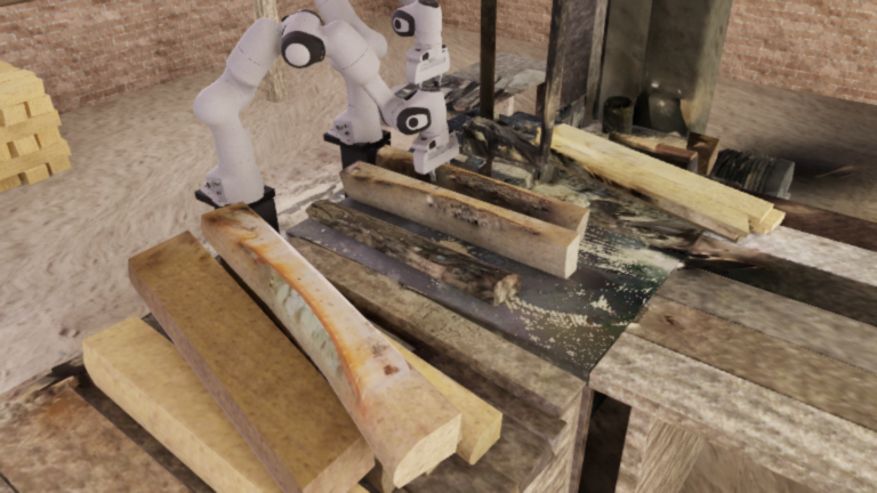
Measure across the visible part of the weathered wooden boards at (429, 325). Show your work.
True size ≈ 11.2 cm
Edges: (421, 341), (440, 304)
Size in pixels = √((440 − 421)² + (341 − 304)²) = 42 px
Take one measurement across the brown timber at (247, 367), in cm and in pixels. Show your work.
True size ≈ 18.0 cm
Edges: (211, 394), (287, 339)
Size in pixels = √((287 − 211)² + (394 − 339)²) = 94 px
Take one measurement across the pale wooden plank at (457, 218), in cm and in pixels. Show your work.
True size ≈ 12.9 cm
Edges: (452, 236), (465, 196)
Size in pixels = √((465 − 452)² + (236 − 196)²) = 42 px
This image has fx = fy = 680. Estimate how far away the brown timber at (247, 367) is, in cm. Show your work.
Distance = focal length × true size ÷ size in pixels = 680 × 18.0 ÷ 94 = 130.2 cm
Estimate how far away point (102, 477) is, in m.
1.382
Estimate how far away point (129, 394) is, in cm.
143.5
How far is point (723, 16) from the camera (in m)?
2.629
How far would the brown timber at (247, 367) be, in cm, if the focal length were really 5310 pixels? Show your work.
Distance = focal length × true size ÷ size in pixels = 5310 × 18.0 ÷ 94 = 1016.8 cm
